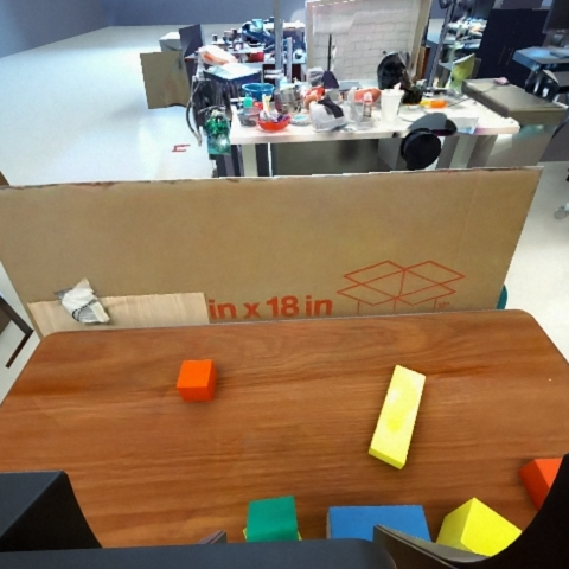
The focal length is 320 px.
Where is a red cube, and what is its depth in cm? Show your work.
Pixel: (192, 385)
Opposite edges: (196, 360), (196, 400)
Apparent span = 400 - 360 = 40 px
Actual span ≈ 3.9 cm
Depth = focal length * actual span / apparent span = 320 * 3.9 / 40 = 31.2 cm
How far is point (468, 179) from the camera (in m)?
0.34
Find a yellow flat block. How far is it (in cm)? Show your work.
Pixel: (401, 383)
Opposite edges: (385, 461), (413, 371)
Apparent span = sqrt((413 - 385)^2 + (461 - 371)^2) = 94 px
Actual span ≈ 9.1 cm
Depth = focal length * actual span / apparent span = 320 * 9.1 / 94 = 31.0 cm
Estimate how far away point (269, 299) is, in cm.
40.4
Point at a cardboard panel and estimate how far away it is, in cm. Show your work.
Pixel: (88, 234)
Opposite edges: (1, 263), (519, 240)
Apparent span = sqrt((519 - 1)^2 + (263 - 240)^2) = 519 px
Actual span ≈ 60.2 cm
Depth = focal length * actual span / apparent span = 320 * 60.2 / 519 = 37.1 cm
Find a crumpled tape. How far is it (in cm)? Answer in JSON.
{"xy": [81, 308], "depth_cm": 39.1}
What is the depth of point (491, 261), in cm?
38.7
